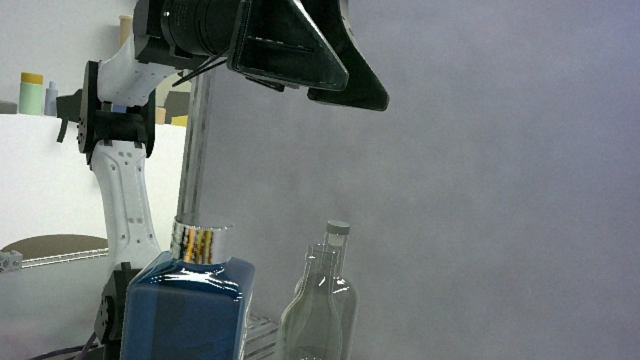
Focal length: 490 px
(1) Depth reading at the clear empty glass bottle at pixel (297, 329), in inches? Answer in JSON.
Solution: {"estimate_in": 16.7}
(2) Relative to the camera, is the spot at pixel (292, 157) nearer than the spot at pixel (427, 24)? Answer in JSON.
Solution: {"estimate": false}
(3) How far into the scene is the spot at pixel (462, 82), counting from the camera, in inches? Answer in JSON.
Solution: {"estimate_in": 25.5}
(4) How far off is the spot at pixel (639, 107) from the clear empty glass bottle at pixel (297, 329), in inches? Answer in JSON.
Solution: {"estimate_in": 17.5}
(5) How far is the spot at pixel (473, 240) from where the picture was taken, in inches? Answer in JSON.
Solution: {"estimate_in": 25.5}
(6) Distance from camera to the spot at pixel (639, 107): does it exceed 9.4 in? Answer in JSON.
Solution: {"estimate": true}
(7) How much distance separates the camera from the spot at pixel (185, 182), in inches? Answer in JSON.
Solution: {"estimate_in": 36.3}
